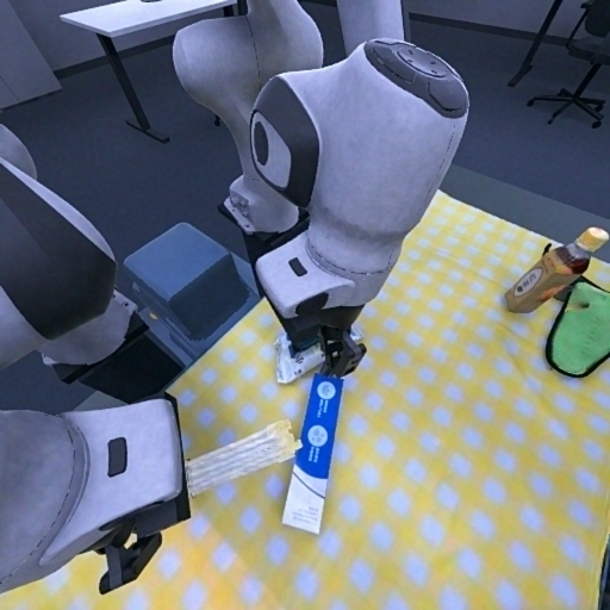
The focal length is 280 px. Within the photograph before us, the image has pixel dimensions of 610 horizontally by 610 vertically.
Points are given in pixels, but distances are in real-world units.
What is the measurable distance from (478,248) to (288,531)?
72.8 cm

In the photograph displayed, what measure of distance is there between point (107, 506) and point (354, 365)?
25.1 cm

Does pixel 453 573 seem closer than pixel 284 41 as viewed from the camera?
Yes

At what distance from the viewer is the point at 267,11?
0.40 m

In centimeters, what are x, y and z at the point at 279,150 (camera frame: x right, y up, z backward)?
(-2.0, 11.8, -21.2)

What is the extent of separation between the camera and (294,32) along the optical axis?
43.5 cm

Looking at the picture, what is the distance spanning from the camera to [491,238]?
2.359 ft

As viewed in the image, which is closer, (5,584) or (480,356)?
(5,584)

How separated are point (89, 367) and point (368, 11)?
2.230 feet

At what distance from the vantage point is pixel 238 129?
52.4 cm

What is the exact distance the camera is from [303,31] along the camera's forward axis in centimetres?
44.2

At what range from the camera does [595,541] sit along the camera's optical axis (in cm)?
39.1

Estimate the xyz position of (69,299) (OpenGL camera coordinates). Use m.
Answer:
(-0.133, 0.003, -0.156)

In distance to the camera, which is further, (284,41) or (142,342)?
(142,342)

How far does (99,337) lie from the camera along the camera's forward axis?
0.52 m

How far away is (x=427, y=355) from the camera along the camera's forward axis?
547 mm

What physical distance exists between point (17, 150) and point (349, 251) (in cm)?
41.0
